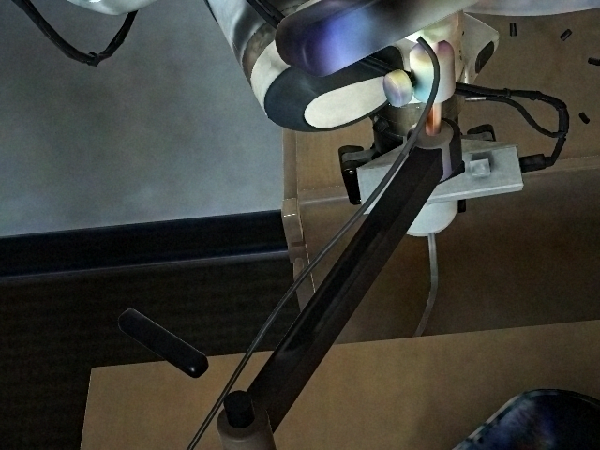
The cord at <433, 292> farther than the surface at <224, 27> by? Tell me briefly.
The cord at <433, 292> is farther by 22.6 centimetres.
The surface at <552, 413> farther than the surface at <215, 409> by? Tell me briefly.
The surface at <552, 413> is farther by 26.3 centimetres.
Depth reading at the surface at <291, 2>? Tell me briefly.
About 105.5 centimetres from the camera.
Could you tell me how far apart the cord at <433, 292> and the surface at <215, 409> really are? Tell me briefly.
About 57.3 centimetres.
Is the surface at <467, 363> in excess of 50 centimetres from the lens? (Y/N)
Y
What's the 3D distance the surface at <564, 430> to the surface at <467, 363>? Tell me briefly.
It comes to 12.5 centimetres.
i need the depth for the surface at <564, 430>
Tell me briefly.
I'd say 103.2 centimetres.
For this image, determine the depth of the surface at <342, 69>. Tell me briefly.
The depth is 103.3 centimetres.
